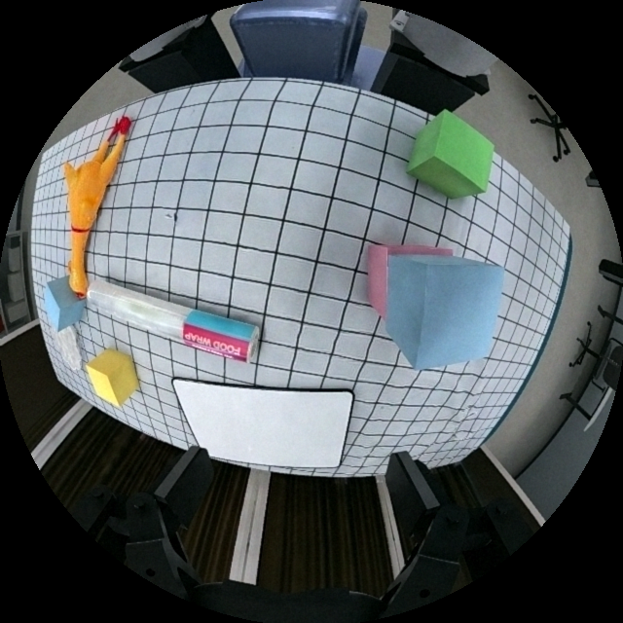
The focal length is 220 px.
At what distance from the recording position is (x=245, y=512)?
1.129ft

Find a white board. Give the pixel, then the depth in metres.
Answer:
[220, 408], 0.317 metres

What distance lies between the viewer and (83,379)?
0.332 m

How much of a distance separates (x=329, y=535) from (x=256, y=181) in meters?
0.826

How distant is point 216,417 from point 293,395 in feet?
0.505

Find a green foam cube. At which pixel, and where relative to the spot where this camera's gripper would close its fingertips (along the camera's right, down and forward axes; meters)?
[447, 154], offset (0.136, -0.223, 0.054)

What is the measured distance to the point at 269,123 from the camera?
186 millimetres

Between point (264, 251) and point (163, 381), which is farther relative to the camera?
point (163, 381)

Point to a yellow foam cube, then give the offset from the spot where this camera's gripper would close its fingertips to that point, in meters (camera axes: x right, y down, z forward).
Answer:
(103, 369), offset (-0.344, 0.025, 0.151)

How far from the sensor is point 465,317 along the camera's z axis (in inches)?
4.70

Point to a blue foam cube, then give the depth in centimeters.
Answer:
(71, 313), 23.2 centimeters

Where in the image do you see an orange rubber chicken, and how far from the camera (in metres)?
(93, 198), 0.179 metres

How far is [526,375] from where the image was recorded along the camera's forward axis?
0.317 m

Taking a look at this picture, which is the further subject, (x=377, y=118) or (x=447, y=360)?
(x=377, y=118)

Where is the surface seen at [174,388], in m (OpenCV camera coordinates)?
(-0.236, 0.134, 0.307)

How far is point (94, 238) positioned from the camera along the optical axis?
224mm

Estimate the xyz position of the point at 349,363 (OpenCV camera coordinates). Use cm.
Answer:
(5.3, 7.2, 28.9)

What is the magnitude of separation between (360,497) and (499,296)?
86.7cm

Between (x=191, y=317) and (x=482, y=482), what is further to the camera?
(x=482, y=482)

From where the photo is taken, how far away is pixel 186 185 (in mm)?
212

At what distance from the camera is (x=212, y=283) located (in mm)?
255

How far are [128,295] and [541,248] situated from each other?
2.248 ft

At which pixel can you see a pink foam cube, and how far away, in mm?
(381, 253), 192 mm
